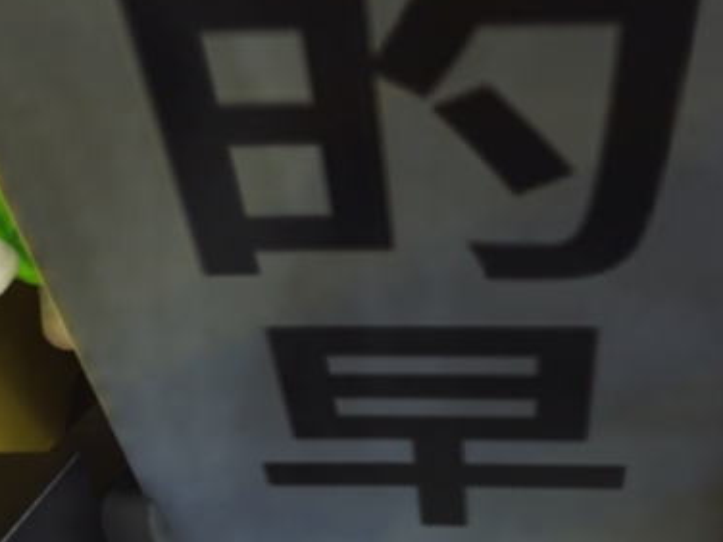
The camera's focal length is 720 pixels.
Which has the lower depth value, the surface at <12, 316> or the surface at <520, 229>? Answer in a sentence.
Pretty sure it's the surface at <520, 229>.
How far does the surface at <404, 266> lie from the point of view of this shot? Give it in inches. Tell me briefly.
About 1.2 in from the camera.
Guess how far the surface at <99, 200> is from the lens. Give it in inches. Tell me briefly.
About 1.2 in.
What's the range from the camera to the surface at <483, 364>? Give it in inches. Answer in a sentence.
The surface at <483, 364> sits about 1.3 in away.
